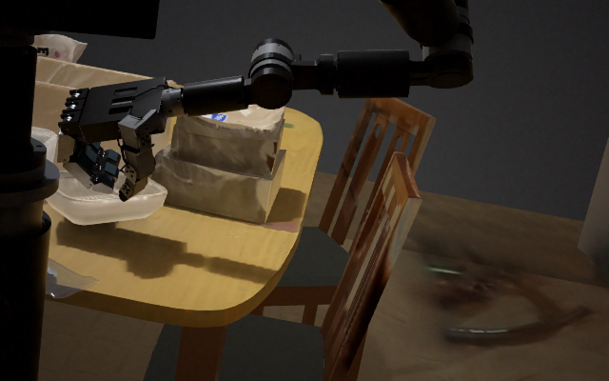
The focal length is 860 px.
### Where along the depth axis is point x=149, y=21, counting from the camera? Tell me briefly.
Point x=149, y=21 lies at roughly 0.83 m from the camera.

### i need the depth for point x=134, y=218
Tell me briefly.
Point x=134, y=218 has a depth from the camera of 1.39 m.

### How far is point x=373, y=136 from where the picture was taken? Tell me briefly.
From the lens, point x=373, y=136 is about 2.20 m away.

